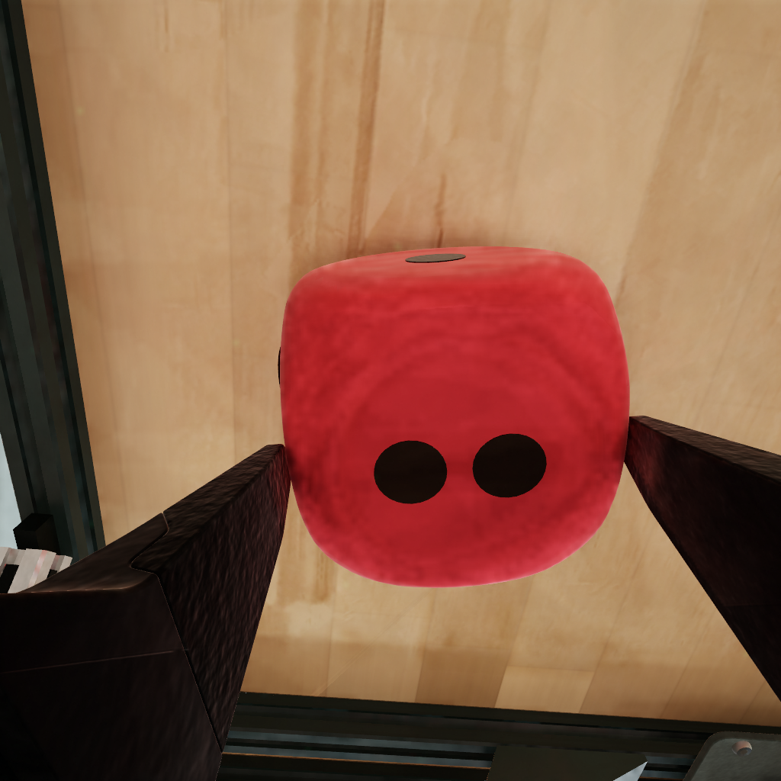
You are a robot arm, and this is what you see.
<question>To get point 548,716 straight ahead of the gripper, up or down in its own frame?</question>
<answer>down</answer>
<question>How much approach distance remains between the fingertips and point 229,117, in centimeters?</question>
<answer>7.3</answer>
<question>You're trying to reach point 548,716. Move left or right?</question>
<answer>right</answer>
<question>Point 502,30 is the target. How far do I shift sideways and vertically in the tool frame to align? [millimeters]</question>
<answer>20 to the right and 103 up</answer>
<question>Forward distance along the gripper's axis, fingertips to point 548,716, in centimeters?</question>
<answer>6.6</answer>
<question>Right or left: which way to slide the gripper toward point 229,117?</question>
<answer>left</answer>
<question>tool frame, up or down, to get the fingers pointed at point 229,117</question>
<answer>up</answer>
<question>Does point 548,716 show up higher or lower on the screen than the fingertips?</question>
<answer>lower</answer>
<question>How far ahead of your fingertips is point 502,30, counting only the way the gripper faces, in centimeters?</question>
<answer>7.3</answer>
